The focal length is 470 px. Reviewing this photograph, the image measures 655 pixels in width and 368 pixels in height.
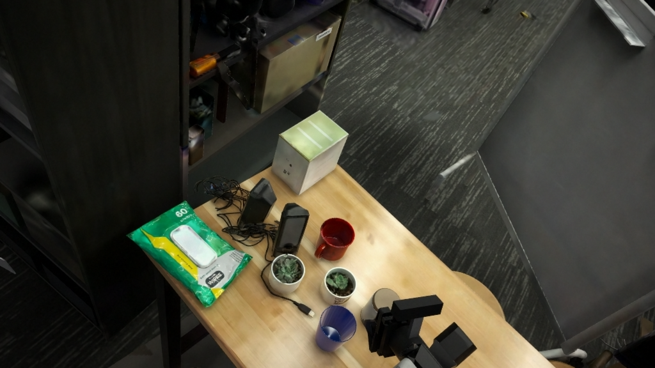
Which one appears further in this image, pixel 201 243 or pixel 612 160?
pixel 612 160

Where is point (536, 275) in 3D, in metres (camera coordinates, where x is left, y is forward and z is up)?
(-1.014, 2.290, -0.444)

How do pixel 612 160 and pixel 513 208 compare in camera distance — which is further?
pixel 513 208

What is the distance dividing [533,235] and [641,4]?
1.086 metres

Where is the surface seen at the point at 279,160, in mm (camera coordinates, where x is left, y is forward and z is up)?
(131, 1303, 66)

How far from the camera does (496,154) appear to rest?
8.544 feet

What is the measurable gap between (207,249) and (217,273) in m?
0.064

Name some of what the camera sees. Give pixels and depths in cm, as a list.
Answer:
- white plant pot (332,289): 113.5 cm
- red mug (333,232): 125.9 cm
- blue cup (339,330): 110.4 cm
- black cable (302,306): 112.0 cm
- black speaker (252,207): 112.8 cm
- white box (309,156): 122.3 cm

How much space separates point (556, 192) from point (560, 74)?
1.771 ft

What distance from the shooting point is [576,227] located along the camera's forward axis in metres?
2.062

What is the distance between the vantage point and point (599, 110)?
6.391 ft

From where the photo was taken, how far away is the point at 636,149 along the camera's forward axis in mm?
1785

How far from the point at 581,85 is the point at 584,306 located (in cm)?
94.5

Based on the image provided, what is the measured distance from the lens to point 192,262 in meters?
1.096

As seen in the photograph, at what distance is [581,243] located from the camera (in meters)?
2.034

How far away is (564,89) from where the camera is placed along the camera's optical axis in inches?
83.94

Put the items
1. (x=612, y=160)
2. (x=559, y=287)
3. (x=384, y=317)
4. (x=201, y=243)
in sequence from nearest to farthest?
(x=384, y=317), (x=201, y=243), (x=612, y=160), (x=559, y=287)

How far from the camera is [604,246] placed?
1.918 meters
